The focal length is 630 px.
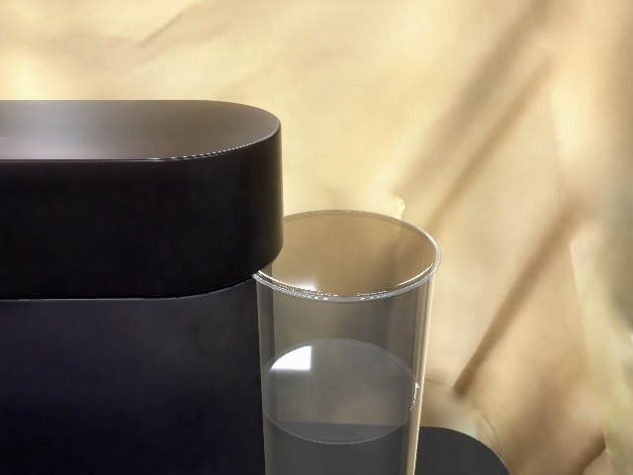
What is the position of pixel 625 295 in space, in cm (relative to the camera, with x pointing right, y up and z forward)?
(26.8, -5.0, 54.3)

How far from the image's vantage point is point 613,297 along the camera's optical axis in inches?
21.95

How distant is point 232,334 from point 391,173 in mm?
338

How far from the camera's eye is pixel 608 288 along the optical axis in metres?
0.559

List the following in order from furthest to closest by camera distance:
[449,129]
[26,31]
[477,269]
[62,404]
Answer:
[477,269] → [449,129] → [26,31] → [62,404]

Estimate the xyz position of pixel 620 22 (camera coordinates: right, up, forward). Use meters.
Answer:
(0.219, 0.155, 0.451)

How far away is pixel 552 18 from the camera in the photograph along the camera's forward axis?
18.53 inches

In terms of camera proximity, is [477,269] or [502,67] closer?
[502,67]

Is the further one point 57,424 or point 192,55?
point 192,55

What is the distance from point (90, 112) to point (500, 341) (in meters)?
0.521

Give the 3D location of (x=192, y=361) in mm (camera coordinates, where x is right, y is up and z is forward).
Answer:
(-55, -55, 275)

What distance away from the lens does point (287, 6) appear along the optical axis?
50.4 cm

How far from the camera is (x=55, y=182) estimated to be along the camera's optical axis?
0.777ft

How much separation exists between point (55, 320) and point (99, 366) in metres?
0.028

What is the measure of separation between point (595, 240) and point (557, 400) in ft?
0.719

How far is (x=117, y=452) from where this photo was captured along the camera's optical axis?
0.295 meters

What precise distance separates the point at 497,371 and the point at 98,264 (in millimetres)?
561

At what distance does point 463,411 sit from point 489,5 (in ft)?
1.638

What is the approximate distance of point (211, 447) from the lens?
29.8 cm

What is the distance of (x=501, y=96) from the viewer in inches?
20.37

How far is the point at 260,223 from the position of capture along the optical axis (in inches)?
10.62

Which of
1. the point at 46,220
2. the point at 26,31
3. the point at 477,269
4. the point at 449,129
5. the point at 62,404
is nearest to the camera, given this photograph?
the point at 46,220
